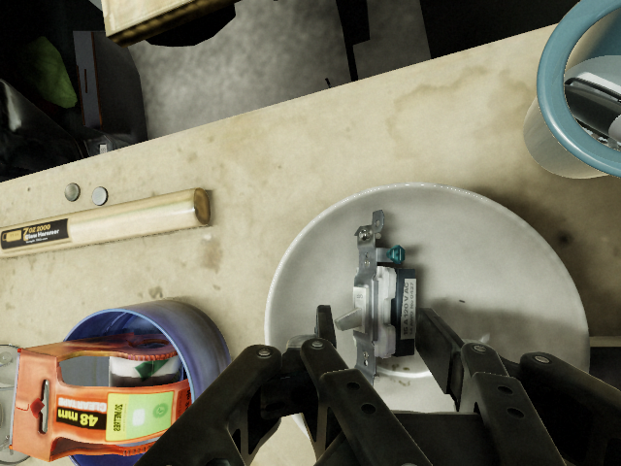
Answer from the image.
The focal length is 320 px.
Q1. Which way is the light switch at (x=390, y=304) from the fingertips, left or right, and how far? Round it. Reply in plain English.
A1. Measured left/right from the fingertips, the light switch sits 0.01 m right.

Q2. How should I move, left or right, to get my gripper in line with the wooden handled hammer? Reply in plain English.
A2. Relative to my fingers, the wooden handled hammer is on my left.

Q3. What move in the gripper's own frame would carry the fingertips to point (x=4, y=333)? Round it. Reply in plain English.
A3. To bring the fingertips to point (x=4, y=333), the gripper must move 0.30 m left, 0.06 m down and 0.12 m forward.

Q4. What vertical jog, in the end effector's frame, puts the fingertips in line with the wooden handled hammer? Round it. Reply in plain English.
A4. In the gripper frame, the vertical correction needed to align with the wooden handled hammer is 0.03 m up.

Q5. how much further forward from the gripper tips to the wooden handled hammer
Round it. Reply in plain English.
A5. The forward distance from the fingertips along the gripper's axis to the wooden handled hammer is 0.08 m.

